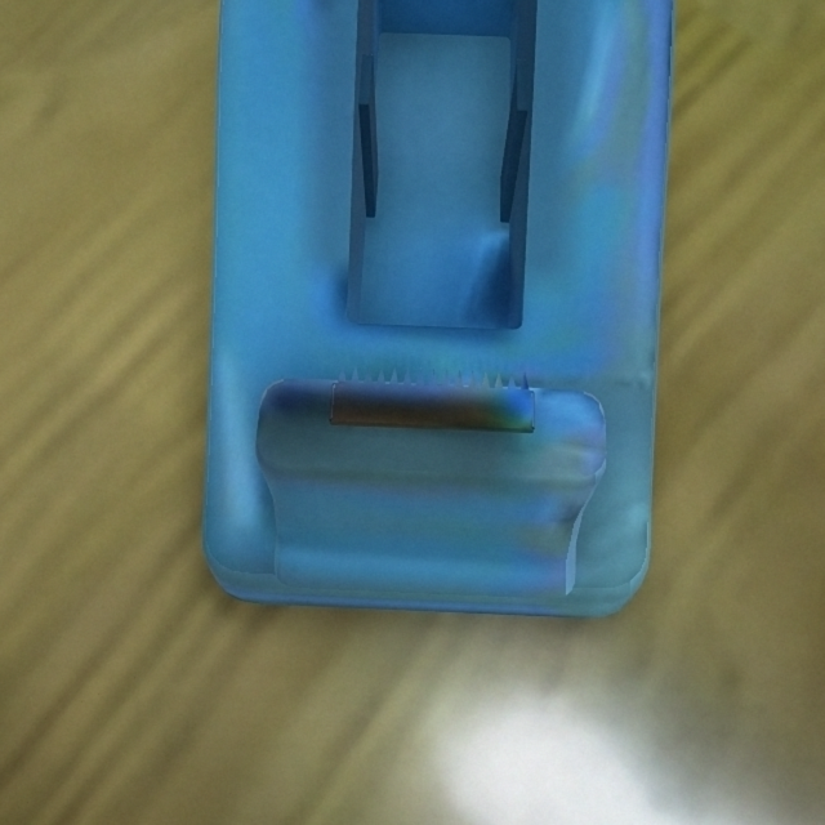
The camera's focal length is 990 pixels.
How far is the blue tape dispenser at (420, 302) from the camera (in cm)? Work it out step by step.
True size ≈ 5.2 cm
Edges: (211, 295), (659, 310)
Size in pixels = √((659 - 211)² + (310 - 295)²) = 448 px
Distance = focal length · true size / size in pixels = 990 · 5.2 / 448 = 11.5 cm
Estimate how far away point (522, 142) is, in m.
0.12
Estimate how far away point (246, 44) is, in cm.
11.4
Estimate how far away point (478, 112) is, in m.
0.15
